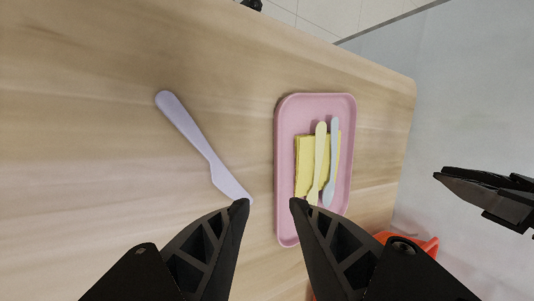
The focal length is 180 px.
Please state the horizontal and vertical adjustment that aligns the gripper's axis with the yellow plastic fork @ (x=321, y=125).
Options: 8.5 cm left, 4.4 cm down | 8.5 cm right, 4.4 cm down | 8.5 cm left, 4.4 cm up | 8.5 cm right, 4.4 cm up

8.5 cm right, 4.4 cm up

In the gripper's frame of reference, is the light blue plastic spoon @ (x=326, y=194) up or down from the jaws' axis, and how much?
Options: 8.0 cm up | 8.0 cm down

8.0 cm down

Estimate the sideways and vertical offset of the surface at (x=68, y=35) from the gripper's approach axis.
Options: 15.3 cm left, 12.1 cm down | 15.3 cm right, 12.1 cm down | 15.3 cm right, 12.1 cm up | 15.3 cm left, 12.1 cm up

15.3 cm left, 12.1 cm up

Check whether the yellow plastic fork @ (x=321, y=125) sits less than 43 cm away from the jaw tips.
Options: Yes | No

Yes

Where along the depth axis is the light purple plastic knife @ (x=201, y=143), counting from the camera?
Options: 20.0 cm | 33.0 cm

20.0 cm

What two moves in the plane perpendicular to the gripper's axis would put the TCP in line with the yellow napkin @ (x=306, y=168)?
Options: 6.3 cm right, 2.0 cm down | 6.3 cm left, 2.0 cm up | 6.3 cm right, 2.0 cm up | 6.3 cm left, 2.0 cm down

6.3 cm right, 2.0 cm down

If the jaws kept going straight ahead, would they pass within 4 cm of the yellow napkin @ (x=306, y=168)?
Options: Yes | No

No

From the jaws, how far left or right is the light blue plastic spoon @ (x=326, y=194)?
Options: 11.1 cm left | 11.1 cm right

11.1 cm right

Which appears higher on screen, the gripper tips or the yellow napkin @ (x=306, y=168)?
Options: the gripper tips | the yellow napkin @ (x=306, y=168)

the yellow napkin @ (x=306, y=168)

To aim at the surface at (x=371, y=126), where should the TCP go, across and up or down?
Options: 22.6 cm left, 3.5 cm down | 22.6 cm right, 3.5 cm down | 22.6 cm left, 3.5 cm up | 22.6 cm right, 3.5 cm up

22.6 cm right, 3.5 cm up

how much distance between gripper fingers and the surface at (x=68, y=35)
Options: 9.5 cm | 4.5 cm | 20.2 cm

20.2 cm

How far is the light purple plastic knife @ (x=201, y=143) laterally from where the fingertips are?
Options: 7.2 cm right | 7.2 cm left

7.2 cm left

